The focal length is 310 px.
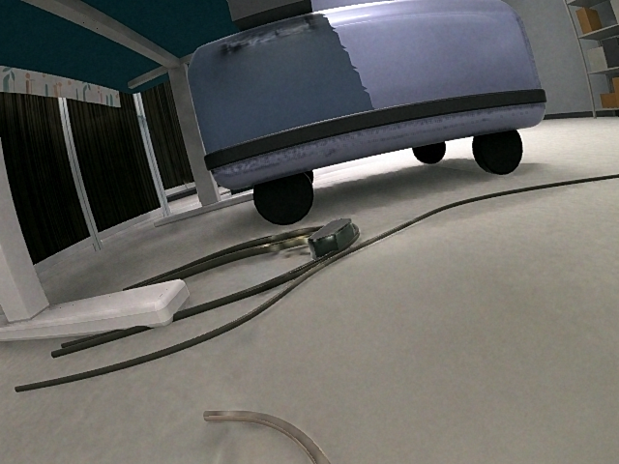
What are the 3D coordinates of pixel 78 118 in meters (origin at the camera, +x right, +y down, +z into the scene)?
(-1.032, -0.508, 1.052)

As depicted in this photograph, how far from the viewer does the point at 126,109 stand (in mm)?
1371

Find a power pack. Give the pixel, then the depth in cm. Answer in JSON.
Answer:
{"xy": [342, 232], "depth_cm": 38.2}

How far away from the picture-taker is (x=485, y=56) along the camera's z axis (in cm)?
45.3

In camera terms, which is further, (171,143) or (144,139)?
(171,143)

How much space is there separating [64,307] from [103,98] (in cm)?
118.5

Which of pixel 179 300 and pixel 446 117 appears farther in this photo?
pixel 446 117

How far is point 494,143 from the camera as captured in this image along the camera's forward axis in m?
0.554

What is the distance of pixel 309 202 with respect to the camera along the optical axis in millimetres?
594

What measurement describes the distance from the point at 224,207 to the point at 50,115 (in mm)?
868

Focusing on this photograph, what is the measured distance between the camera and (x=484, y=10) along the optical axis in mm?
429

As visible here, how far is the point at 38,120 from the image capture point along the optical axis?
2.582 feet

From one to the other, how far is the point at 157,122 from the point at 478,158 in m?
1.733

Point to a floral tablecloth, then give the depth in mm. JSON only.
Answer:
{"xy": [88, 91], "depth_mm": 975}

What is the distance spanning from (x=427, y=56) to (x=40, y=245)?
46.03 inches

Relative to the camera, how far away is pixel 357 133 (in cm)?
50.1

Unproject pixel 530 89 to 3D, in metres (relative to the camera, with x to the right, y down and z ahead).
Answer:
(0.440, -0.284, 0.461)

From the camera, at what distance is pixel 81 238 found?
3.306ft

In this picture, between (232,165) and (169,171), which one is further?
(169,171)
